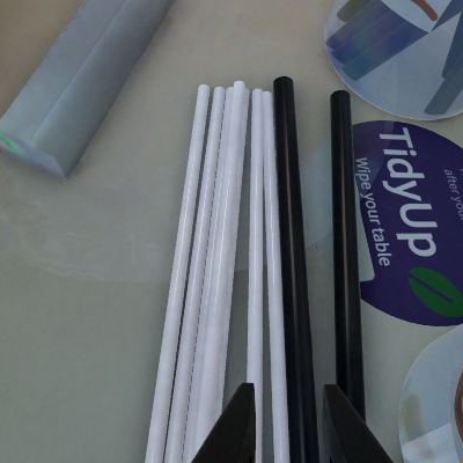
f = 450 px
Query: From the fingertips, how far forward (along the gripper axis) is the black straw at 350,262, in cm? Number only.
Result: 9.6
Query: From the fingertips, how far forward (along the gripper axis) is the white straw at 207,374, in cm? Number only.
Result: 4.7
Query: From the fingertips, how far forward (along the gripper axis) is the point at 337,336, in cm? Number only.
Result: 7.2
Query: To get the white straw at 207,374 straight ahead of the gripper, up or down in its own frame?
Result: down
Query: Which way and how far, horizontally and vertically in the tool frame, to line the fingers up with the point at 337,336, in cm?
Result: right: 2.3; down: 3.6
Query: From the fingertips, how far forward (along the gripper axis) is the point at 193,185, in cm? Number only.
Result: 11.5
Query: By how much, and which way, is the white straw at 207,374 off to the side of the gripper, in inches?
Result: left: 1.1
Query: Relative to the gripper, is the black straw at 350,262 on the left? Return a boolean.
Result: false
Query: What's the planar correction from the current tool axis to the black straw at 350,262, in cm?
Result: right: 3.0; down: 1.4
